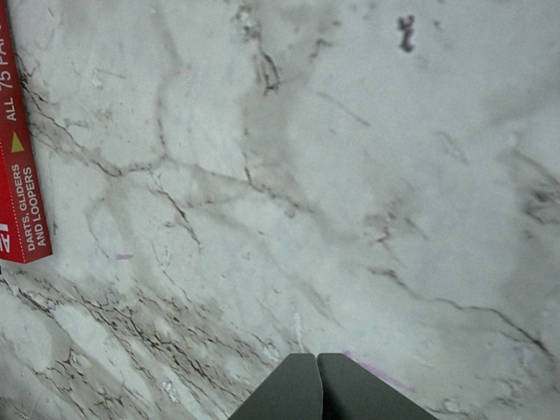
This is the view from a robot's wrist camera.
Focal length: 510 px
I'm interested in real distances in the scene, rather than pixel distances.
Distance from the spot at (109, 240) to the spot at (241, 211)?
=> My estimate is 0.081 m.
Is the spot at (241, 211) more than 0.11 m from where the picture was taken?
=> Yes.
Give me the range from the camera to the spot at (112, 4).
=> 0.198 m, roughly.
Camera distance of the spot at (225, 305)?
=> Roughly 0.204 m from the viewpoint.
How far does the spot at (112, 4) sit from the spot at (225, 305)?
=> I'd say 0.125 m.
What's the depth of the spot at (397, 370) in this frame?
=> 0.167 m, roughly.
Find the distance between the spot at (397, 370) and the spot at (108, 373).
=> About 0.161 m.
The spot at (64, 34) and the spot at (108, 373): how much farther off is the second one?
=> 0.045 m.
